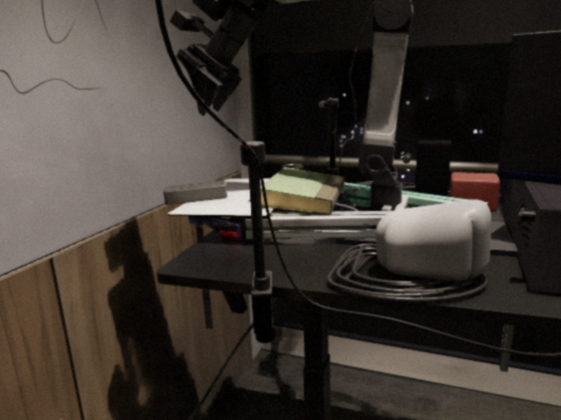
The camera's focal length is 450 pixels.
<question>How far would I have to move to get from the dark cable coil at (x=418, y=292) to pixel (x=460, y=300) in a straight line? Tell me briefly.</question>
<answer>~6.0 cm</answer>
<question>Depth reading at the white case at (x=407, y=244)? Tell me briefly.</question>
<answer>Looks like 61.6 cm.</answer>
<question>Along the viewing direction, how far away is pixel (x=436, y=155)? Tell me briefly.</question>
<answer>Close to 92.4 cm.</answer>
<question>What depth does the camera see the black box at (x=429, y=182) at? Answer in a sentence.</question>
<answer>The black box at (x=429, y=182) sits about 94.5 cm away.</answer>
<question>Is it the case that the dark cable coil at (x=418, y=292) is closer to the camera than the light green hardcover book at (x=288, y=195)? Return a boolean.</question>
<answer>True</answer>
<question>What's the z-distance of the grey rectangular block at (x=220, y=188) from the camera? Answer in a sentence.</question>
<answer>Its depth is about 92.3 cm.</answer>
